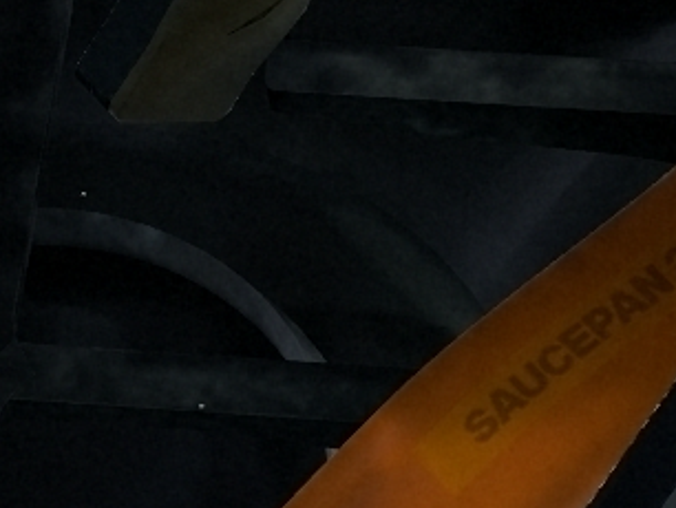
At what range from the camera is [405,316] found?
2.385 feet

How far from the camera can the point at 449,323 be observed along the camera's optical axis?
728 millimetres

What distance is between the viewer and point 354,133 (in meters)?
0.754

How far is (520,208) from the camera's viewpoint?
0.741 metres

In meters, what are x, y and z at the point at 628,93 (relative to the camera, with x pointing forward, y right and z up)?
(0.689, 0.045, 0.025)

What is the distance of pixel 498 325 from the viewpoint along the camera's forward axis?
0.495 metres

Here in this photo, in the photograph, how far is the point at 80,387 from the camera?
26.12 inches

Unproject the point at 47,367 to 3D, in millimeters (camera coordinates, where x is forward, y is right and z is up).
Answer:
(666, -43, -17)

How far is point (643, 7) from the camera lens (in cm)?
74.4

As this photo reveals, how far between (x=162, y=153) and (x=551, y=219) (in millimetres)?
67

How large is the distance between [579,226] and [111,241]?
0.077m

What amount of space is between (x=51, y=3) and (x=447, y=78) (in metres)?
0.064

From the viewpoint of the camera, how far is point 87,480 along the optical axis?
71.1 cm

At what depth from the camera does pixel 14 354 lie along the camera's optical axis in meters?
0.667

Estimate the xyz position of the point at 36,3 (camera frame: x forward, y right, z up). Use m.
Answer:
(0.704, -0.048, 0.040)
